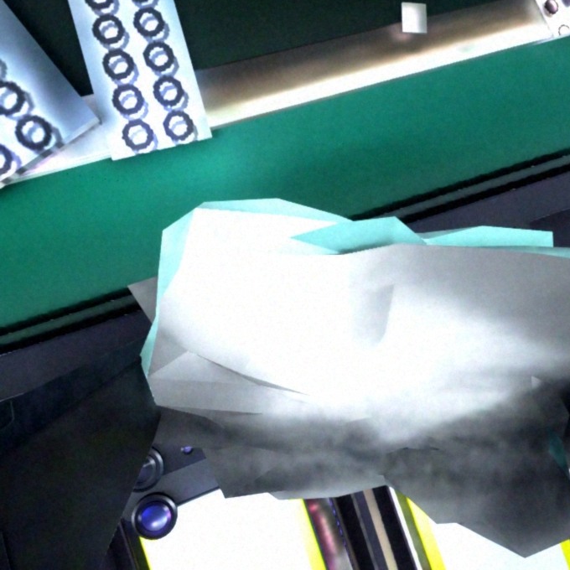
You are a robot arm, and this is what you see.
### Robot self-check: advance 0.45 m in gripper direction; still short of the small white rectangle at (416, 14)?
no

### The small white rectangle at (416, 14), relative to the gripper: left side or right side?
right

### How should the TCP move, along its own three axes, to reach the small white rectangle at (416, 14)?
right: 0.039 m; up: 0.086 m; forward: 0.199 m

